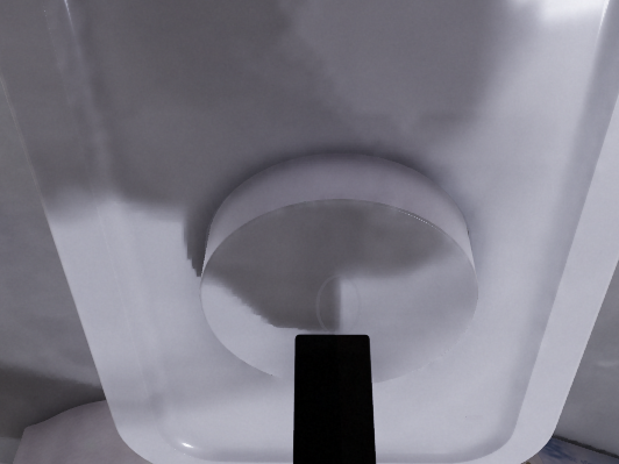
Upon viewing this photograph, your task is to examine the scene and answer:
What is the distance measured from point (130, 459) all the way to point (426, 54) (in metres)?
0.361

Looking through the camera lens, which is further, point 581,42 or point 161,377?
point 161,377

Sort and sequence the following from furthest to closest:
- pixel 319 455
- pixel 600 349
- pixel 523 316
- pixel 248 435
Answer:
1. pixel 600 349
2. pixel 248 435
3. pixel 523 316
4. pixel 319 455

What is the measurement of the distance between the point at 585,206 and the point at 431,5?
0.155ft

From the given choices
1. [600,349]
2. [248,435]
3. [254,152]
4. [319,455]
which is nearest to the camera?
[319,455]

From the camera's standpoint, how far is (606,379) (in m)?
0.432

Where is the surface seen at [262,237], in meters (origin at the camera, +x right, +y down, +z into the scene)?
(-0.008, 0.001, 0.127)

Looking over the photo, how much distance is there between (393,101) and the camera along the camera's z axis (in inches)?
4.80

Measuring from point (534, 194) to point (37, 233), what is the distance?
284 mm

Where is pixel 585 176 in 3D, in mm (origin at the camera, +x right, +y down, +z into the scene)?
(47, -9, 129)

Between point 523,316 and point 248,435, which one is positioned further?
point 248,435

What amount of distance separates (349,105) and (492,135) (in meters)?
0.024

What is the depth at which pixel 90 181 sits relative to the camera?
0.132 m

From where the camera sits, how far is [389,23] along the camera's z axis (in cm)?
11.3

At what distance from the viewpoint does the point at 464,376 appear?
170 millimetres

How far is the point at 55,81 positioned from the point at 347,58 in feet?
0.147

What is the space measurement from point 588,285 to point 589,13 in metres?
0.057

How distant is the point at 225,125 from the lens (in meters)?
0.126

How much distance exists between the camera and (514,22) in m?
0.112

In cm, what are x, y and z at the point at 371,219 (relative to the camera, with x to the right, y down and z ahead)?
(1.0, -0.2, 12.4)

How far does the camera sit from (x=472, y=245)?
14.3cm

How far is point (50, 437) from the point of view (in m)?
0.454

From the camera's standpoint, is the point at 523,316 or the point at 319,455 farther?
the point at 523,316
